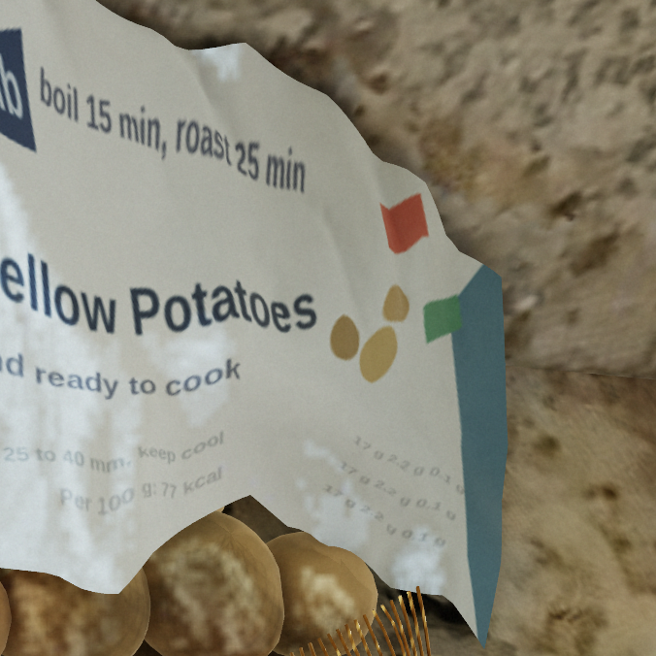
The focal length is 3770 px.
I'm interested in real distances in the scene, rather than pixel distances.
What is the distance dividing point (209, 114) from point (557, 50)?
79 millimetres

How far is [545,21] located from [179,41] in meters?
0.070

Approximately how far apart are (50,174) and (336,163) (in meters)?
0.078

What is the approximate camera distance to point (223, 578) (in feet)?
2.123

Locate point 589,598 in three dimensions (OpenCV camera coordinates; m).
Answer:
(0.050, 0.051, 0.719)

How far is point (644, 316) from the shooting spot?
76.6 cm

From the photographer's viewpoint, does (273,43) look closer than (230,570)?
No

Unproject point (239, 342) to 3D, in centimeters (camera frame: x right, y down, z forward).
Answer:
(-1.5, 0.2, 62.0)

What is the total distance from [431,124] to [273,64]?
0.122 ft

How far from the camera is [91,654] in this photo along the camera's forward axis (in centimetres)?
63.5

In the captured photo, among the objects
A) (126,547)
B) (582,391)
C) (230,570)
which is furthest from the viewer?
(582,391)

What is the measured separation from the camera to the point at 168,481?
616 millimetres

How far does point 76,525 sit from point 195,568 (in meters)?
0.054

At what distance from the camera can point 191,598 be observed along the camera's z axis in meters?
0.647

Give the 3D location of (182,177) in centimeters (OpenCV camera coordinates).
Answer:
(-2.5, -2.6, 64.7)

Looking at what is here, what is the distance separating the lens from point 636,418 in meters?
0.767

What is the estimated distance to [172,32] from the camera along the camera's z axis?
0.683 meters

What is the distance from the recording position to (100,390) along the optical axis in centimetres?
60.4

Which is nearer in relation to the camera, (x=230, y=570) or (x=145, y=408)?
(x=145, y=408)

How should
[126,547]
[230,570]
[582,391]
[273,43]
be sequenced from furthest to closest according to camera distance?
[582,391] → [273,43] → [230,570] → [126,547]

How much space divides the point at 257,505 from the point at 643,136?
105 millimetres

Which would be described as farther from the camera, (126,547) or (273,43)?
(273,43)

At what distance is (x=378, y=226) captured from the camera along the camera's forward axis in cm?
67.9
